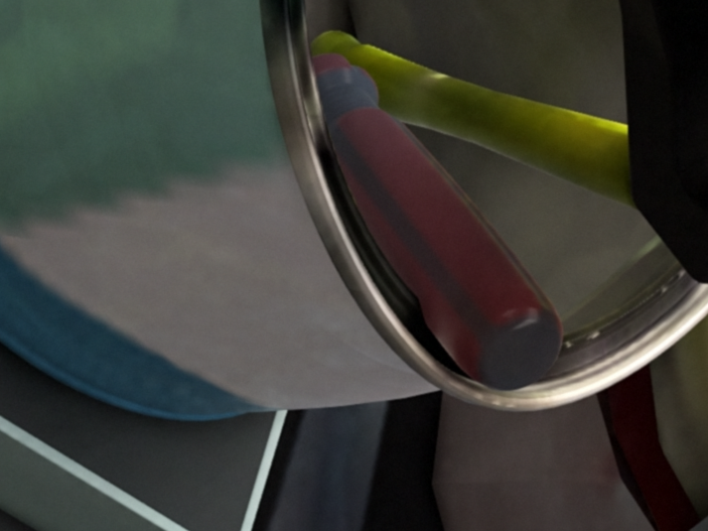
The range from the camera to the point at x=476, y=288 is 28 cm.
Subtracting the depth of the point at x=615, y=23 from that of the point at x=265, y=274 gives -6 cm.
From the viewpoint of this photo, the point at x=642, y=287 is 33 cm away.
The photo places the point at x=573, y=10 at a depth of 37 cm.
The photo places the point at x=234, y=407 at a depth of 36 cm.
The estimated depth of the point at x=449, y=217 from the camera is 29 cm.
